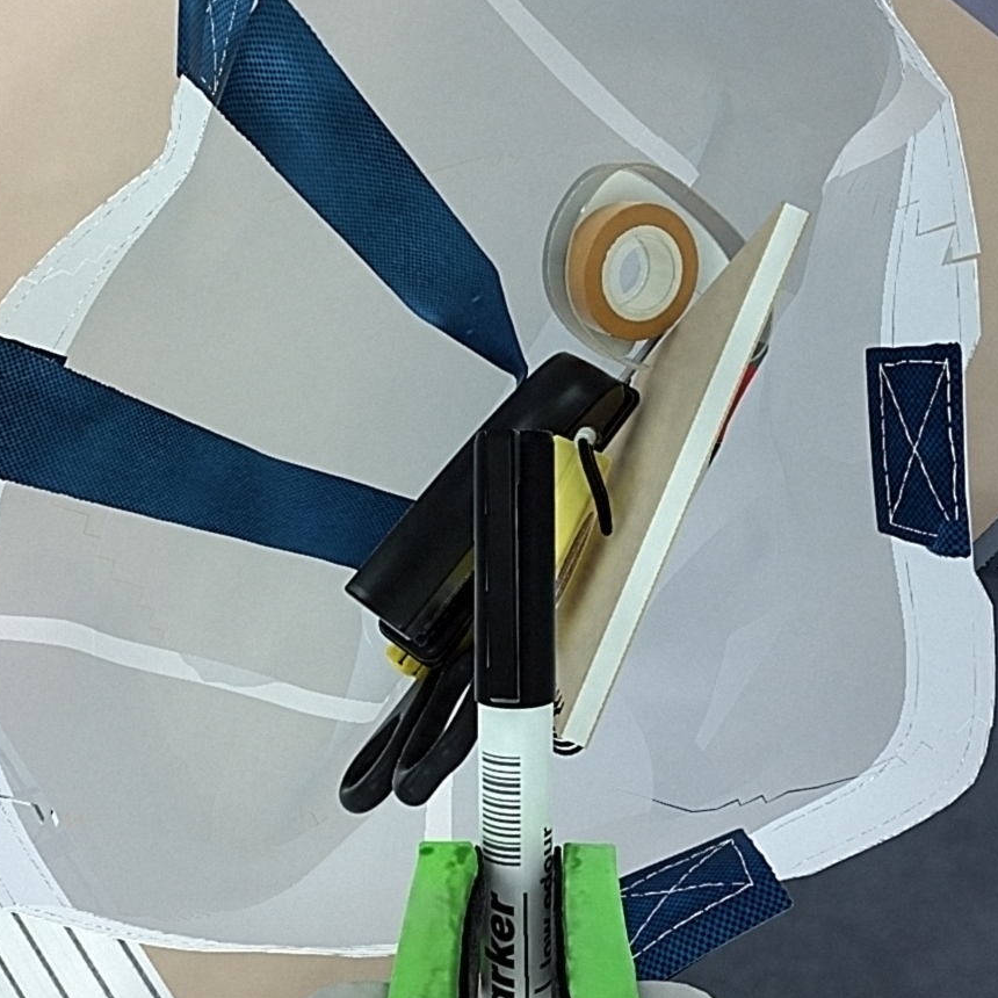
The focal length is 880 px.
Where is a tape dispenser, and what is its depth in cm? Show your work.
Location: (606, 317)
Opposite edges: (569, 332), (682, 182)
Apparent span = √((682 - 569)² + (332 - 182)²) = 188 px
Physical span ≈ 6.5 cm
Depth = focal length · physical span / apparent span = 880 · 6.5 / 188 = 30.4 cm
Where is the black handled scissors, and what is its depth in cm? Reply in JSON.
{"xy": [412, 759], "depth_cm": 27.2}
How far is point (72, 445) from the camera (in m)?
0.243
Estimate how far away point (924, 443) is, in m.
0.157
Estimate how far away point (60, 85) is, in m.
0.524
